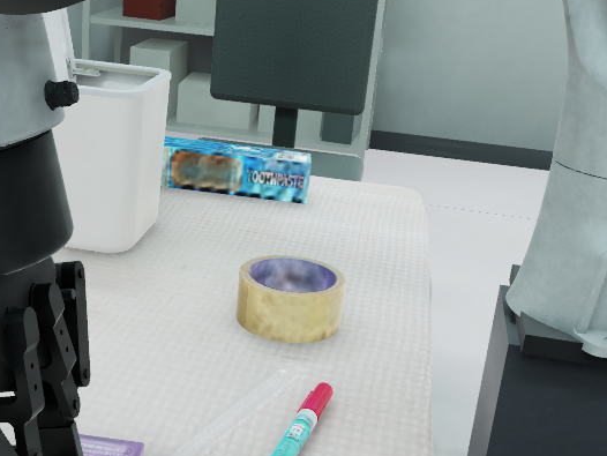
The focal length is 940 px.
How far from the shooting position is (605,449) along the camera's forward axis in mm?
853

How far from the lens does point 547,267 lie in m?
0.841

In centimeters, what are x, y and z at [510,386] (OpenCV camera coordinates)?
(18.2, 14.0, 84.6)

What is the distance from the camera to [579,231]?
81.4cm

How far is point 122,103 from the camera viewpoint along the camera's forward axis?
0.867 m

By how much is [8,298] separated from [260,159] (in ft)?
2.524

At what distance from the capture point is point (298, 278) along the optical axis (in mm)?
852

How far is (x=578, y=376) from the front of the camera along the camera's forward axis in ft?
2.738

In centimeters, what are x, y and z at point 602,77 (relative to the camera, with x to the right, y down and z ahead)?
(24.0, -12.1, 78.2)

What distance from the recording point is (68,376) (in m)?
0.415

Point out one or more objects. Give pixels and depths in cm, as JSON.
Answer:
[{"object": "tan tape roll", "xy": [317, 288], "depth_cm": 84.5}, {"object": "blue long package", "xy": [278, 182], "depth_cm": 113.4}, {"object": "teal marker", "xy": [294, 441], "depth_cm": 61.6}]

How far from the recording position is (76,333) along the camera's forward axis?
430mm

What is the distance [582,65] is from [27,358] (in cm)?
57.9

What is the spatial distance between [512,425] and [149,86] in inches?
18.19
